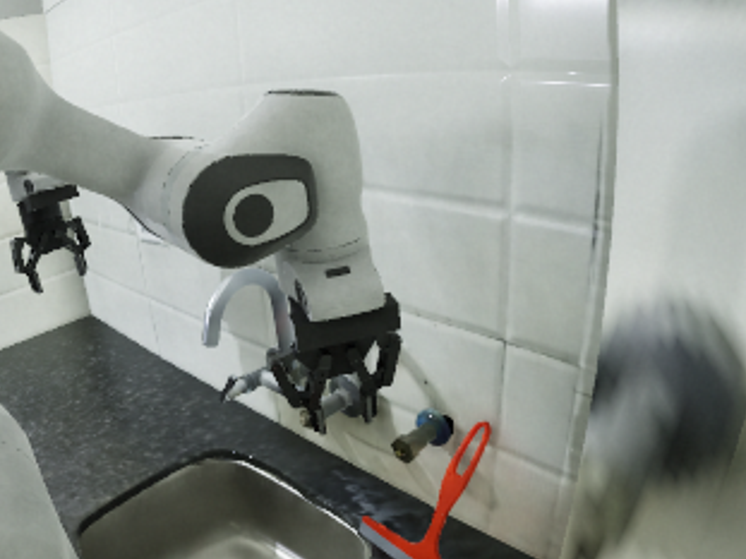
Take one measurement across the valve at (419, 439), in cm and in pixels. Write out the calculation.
Physical span: about 8.5 cm
Edge pixels: (399, 460), (444, 415)
Span in pixels = sqrt((444 - 399)^2 + (460 - 415)^2) = 64 px
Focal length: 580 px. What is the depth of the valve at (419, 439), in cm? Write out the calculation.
Depth = focal length * physical span / span in pixels = 580 * 8.5 / 64 = 77.0 cm
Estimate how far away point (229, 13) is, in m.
0.786
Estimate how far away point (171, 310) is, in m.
1.220
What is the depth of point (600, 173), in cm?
50.0
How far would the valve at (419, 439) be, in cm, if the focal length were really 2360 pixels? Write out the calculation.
Depth = focal length * physical span / span in pixels = 2360 * 8.5 / 64 = 313.4 cm
